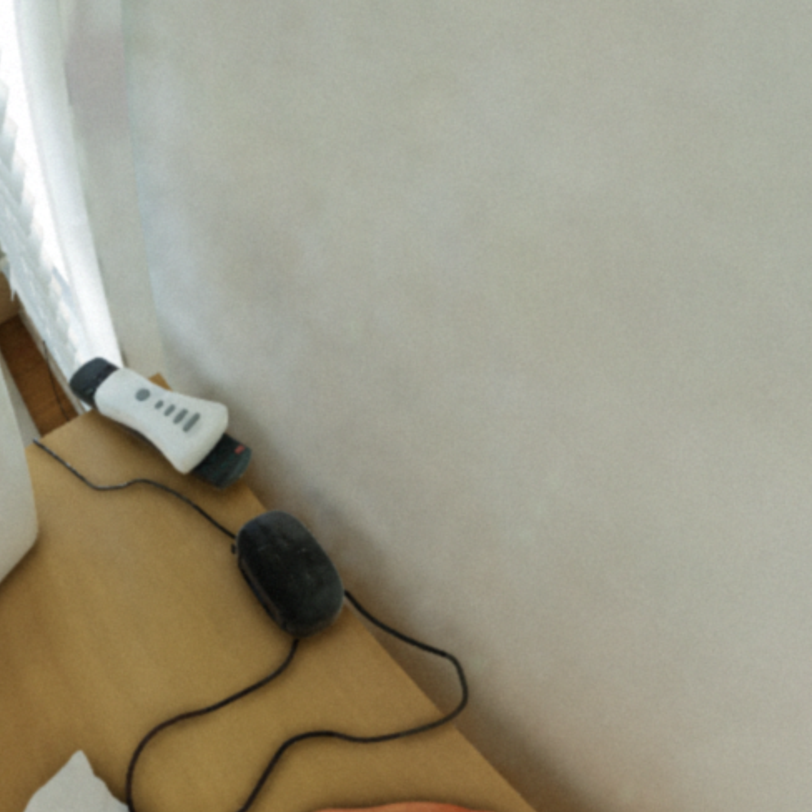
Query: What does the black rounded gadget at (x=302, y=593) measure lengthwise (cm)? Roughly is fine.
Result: 11
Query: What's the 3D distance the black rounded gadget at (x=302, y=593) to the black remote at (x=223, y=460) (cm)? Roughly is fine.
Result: 15
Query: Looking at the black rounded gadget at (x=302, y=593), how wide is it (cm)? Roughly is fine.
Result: 7
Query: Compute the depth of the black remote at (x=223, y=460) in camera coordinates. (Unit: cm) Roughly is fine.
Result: 51
